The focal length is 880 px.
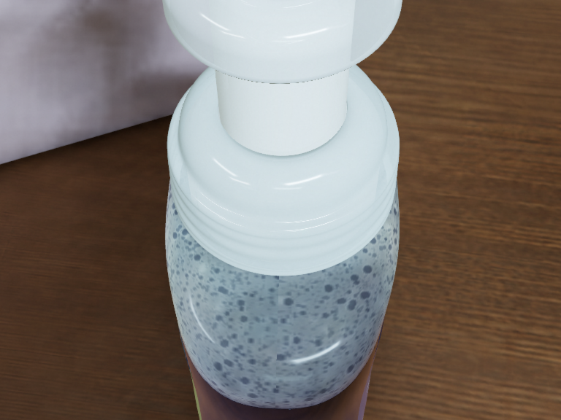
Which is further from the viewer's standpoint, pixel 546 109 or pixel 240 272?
pixel 546 109

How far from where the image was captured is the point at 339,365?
0.533 feet

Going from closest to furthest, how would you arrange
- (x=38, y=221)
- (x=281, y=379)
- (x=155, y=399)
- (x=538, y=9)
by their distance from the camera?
(x=281, y=379)
(x=155, y=399)
(x=38, y=221)
(x=538, y=9)

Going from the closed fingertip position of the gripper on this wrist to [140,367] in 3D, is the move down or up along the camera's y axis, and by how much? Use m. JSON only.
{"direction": "down", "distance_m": 0.022}

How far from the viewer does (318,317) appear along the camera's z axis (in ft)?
0.533

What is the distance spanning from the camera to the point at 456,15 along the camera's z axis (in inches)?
13.61

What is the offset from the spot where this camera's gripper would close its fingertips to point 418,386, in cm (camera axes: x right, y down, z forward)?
(4.0, 2.6, 16.5)

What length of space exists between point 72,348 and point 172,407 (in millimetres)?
37

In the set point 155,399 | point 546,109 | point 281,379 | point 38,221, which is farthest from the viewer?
point 546,109

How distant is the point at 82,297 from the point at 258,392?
0.435ft

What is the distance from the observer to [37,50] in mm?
268

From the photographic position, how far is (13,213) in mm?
298

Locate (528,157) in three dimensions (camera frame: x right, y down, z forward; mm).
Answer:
(86, -18, 309)

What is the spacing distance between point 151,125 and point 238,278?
164mm

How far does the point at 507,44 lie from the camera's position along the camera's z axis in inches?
13.28

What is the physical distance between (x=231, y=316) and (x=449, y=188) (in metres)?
0.157

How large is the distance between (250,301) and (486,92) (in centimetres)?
19.0

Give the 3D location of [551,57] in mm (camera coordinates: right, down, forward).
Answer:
(101, -57, 334)

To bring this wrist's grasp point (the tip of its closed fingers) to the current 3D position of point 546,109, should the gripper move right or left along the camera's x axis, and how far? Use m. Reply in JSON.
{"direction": "right", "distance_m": 0.094}

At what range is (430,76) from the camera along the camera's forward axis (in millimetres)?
329

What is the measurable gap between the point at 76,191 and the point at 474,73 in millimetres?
151

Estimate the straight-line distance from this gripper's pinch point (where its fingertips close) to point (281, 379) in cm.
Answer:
6.2

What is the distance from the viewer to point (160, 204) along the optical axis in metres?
0.299

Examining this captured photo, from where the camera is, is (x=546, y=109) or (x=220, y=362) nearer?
(x=220, y=362)

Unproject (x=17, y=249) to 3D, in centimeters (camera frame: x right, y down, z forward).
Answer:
(-8.7, 1.3, 29.0)

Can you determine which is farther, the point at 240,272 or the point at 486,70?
the point at 486,70

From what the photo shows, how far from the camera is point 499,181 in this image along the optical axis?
304 millimetres
